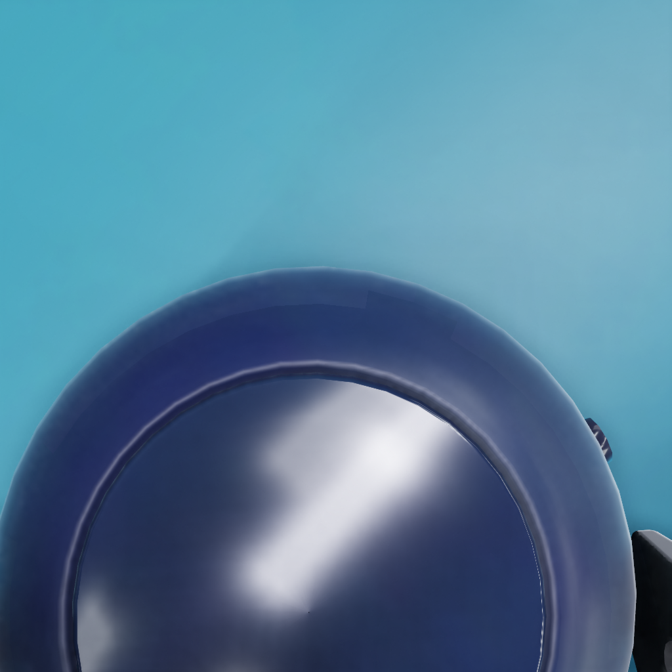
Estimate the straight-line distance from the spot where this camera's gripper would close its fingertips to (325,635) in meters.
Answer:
0.034

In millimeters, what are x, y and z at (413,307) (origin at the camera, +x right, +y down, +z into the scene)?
(9, -3, 94)

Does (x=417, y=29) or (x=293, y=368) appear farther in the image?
(x=417, y=29)

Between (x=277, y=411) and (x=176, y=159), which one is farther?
(x=176, y=159)

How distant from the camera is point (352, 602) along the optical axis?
0.082 metres

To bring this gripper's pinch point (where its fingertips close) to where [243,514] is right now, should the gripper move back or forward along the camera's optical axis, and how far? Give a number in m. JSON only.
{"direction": "back", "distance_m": 0.032}

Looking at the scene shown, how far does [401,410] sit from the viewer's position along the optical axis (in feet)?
0.279

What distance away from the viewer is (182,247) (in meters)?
0.132

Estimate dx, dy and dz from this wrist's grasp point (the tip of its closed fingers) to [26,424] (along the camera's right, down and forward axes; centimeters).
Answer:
(-4.7, -2.1, 1.4)

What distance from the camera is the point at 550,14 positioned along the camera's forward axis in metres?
0.138

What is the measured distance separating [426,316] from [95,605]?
0.047 meters

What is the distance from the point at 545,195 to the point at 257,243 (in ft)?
0.159

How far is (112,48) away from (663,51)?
0.308 feet

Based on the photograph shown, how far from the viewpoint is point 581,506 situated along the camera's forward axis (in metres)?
0.088

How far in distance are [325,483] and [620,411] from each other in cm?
6.5

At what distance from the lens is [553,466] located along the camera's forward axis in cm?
8.7

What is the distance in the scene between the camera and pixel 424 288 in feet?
0.335

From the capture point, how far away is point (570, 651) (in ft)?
0.273

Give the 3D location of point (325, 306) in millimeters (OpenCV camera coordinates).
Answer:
(-1, -3, 92)

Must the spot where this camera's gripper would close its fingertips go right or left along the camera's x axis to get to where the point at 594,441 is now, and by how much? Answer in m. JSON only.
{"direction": "right", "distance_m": 0.035}

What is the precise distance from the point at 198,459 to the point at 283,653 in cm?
2.1

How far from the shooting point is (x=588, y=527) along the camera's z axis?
0.087 m

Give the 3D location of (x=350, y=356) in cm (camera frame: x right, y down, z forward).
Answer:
(0.2, 0.2, 8.7)

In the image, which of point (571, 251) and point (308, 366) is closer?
point (308, 366)

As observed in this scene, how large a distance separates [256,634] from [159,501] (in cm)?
1.7
